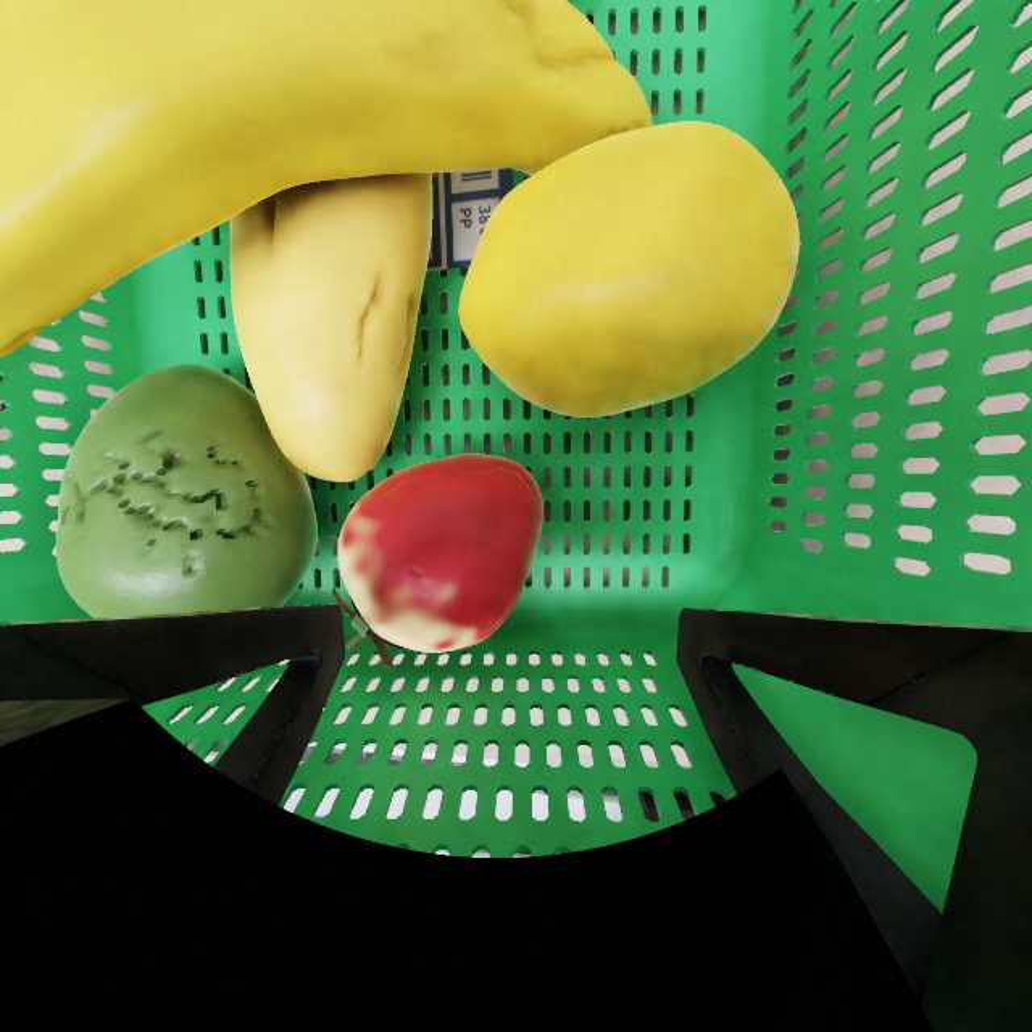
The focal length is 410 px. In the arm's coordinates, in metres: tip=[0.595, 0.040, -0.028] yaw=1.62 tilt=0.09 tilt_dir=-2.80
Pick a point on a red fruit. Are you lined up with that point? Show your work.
Red fruit: pixel (449, 584)
Going straight down, the gripper lands at: (516, 600)
Offset right in the image ≈ -0.016 m
Offset up in the image ≈ 0.010 m
Image right, in the arm's axes = (cos(yaw), sin(yaw)) = (cos(1.62), sin(1.62)) = (-0.049, 0.999)
Image up, in the arm's axes = (-sin(yaw), cos(yaw)) = (-0.999, -0.049)
Move = offset right * image right + offset up * image up = -0.016 * (-0.049, 0.999) + 0.010 * (-0.999, -0.049) = (-0.009, -0.016) m
New position = tip + move = (0.595, 0.040) + (-0.009, -0.016) = (0.586, 0.024) m
Distance to move = sqrt((-0.009)^2 + (-0.016)^2) = 0.018 m
Lined up (within 0.02 m)? 0.018 < 0.02, so yes
